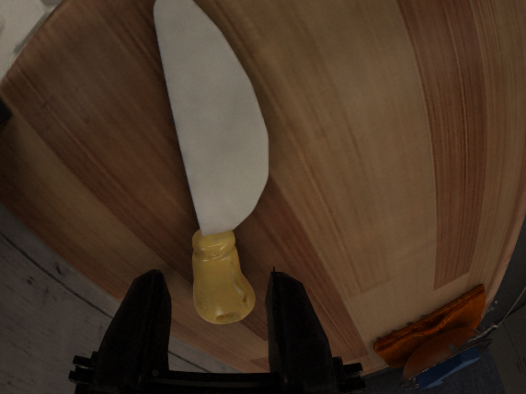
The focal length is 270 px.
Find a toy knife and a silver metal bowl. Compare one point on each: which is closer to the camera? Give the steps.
Toy knife: pixel (237, 168), depth ≈ 8.1 cm
Silver metal bowl: pixel (456, 345), depth ≈ 14.4 cm
Depths: 8.1 < 14.4
Closer to the camera: toy knife
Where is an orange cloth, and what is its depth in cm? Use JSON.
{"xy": [394, 347], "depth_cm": 17.4}
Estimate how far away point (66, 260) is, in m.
0.119
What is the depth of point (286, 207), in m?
0.099
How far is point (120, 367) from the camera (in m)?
0.066
